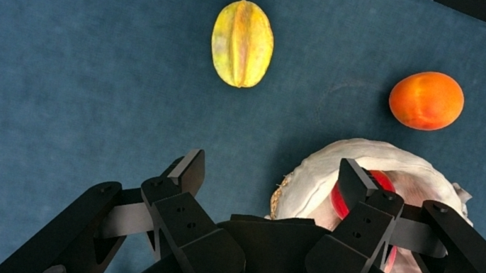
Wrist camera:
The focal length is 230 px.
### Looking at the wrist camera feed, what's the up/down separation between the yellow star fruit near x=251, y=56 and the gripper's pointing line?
In gripper coordinates, the vertical delta from the gripper's pointing axis to the yellow star fruit near x=251, y=56 is 6.9 centimeters up.

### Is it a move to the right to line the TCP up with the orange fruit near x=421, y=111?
Yes.

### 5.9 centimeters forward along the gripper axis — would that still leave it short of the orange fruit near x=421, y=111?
Yes.

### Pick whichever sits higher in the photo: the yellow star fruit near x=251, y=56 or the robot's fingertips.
The yellow star fruit near x=251, y=56 is higher in the photo.

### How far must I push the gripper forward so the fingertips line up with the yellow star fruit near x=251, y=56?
The forward distance from the fingertips along the tool axis to the yellow star fruit near x=251, y=56 is 12.5 centimeters.

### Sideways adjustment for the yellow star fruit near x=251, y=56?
For the fingers to line up with the yellow star fruit near x=251, y=56, the hand should shift 2.3 centimeters left.

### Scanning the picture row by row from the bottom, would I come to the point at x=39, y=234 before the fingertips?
Yes.

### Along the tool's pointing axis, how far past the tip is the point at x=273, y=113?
In the gripper's forward direction, the gap from the tips to the point at x=273, y=113 measures 17.5 centimeters.

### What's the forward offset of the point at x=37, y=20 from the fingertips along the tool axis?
Counting only the direction the gripper points, the point at x=37, y=20 is ahead of the jaw tips by 15.9 centimeters.

